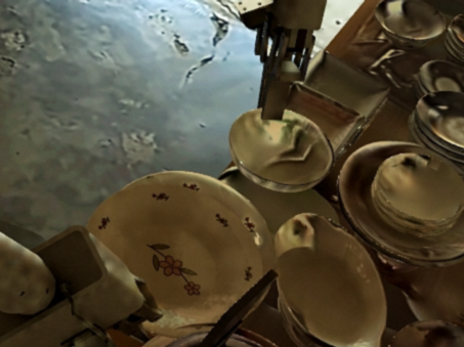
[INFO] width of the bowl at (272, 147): 11.3 centimeters
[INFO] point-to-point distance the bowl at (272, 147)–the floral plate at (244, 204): 7.4 centimeters
